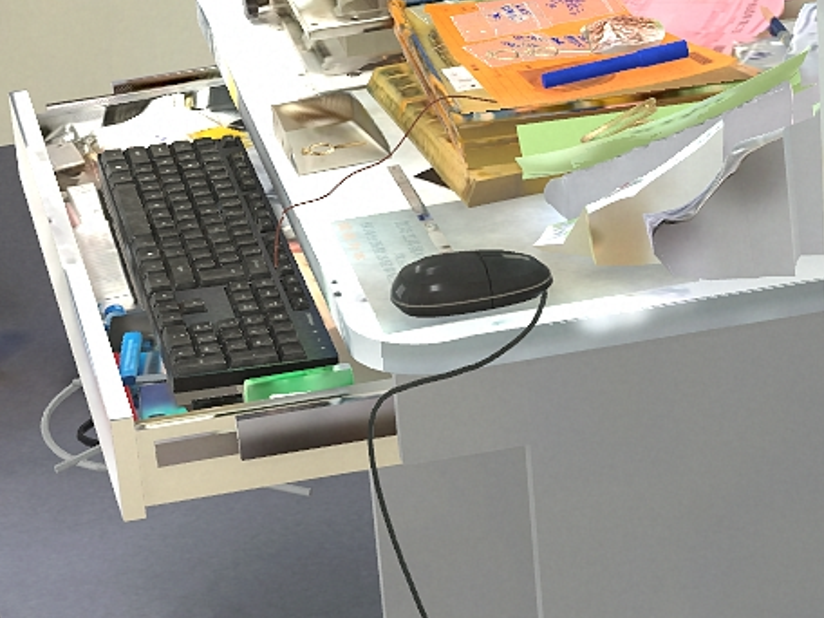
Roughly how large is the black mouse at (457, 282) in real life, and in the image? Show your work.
Physical span ~ 11.2 cm
Opposite edges: (390, 291), (551, 271)
Span in pixels = sqrt((551 - 390)**2 + (291 - 271)**2) = 162 px
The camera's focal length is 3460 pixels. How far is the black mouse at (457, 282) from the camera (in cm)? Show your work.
Distance = focal length * physical span / span in pixels = 3460 * 11.2 / 162 = 239.2 cm
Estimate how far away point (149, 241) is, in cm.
264.5
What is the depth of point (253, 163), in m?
2.847
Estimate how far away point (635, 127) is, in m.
2.407
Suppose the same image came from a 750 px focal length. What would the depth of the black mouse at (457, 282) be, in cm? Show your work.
Distance = focal length * physical span / span in pixels = 750 * 11.2 / 162 = 51.9 cm
